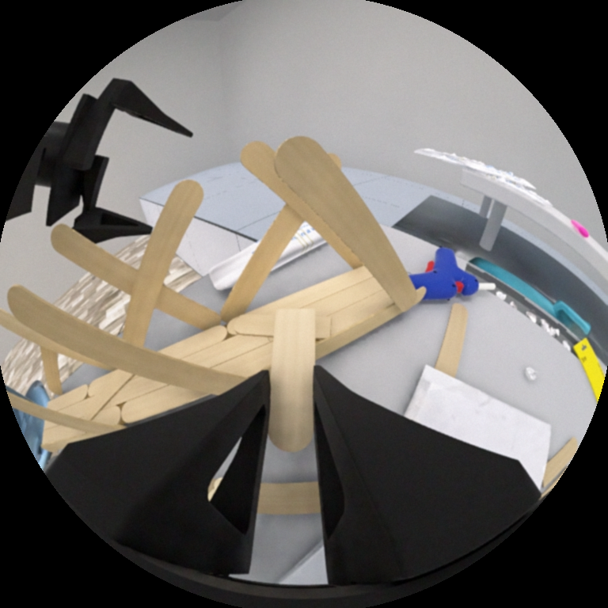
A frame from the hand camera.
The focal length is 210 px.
Verify: the blue hot glue gun at <450, 282> has smaller depth from the camera than the wooden popsicle stick structure at <351, 221>.
No.

Verify: the spot at pixel <176, 220> has smaller depth from the camera than the spot at pixel <332, 196>.
No.

Verify: the spot at pixel <419, 416> has smaller depth from the camera than the spot at pixel <362, 317>.
Yes.

Verify: the spot at pixel <463, 325> has smaller depth from the camera than the spot at pixel <357, 237>.
No.

Check whether the distance from the camera to the spot at pixel <88, 333> exceeds 0.02 m.
Yes.

Calculate the distance from the spot at pixel <176, 220> to the wooden popsicle stick structure at <351, 221>. Use metres. Digits only.
0.09

